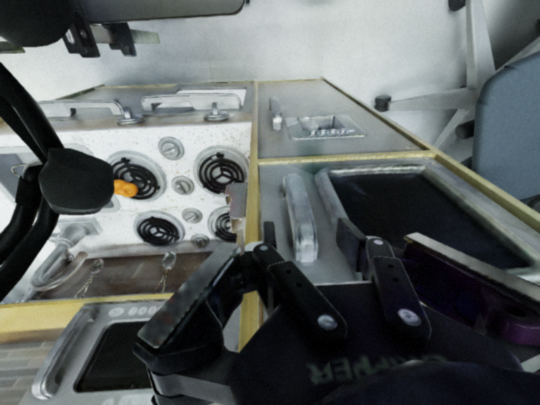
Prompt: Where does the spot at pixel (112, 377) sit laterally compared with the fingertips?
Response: left 25 cm

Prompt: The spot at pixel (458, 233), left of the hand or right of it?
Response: right

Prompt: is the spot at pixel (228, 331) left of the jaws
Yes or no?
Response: yes

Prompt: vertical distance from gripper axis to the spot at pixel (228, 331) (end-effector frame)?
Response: down 23 cm

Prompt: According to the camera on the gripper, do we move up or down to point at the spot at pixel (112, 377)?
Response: down

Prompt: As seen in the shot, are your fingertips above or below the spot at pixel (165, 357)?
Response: above

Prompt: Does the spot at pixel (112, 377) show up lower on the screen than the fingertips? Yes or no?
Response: yes

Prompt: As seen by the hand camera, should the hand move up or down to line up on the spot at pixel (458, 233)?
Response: down

